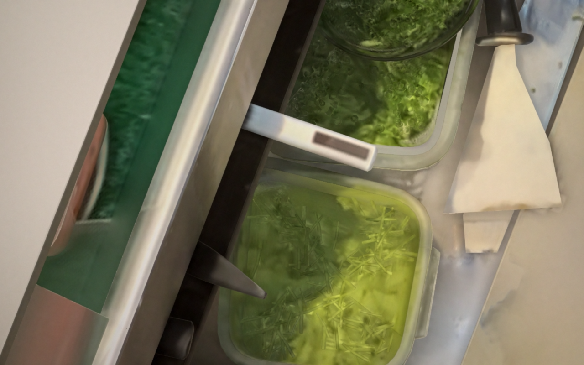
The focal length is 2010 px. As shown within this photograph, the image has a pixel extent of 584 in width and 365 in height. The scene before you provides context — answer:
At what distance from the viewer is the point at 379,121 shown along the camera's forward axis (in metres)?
1.731

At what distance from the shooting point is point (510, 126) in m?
1.763

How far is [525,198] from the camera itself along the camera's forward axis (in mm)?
1755

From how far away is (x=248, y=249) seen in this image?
69.81 inches

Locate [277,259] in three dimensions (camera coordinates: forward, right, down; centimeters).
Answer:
(176.5, -1.3, 6.8)

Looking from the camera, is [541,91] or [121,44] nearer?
[121,44]

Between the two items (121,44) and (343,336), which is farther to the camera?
(343,336)

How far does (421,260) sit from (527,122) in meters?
0.160

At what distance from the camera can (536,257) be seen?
1747 millimetres

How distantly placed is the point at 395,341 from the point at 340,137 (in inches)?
10.06

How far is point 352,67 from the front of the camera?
173.7 centimetres

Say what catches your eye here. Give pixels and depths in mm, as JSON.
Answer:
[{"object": "knife", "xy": [224, 277], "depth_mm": 1549}, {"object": "scraper", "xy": [483, 181], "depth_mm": 1760}, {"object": "white utensil handle", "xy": [305, 131], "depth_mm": 1562}]

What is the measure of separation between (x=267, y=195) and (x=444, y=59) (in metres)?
0.198

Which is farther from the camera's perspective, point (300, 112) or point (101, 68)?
point (300, 112)

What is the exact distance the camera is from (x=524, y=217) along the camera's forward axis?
175.5cm

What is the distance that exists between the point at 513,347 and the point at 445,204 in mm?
139

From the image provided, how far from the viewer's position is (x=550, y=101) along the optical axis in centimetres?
180.0

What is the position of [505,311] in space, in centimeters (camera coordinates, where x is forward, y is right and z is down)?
(174.3, 18.5, 11.2)
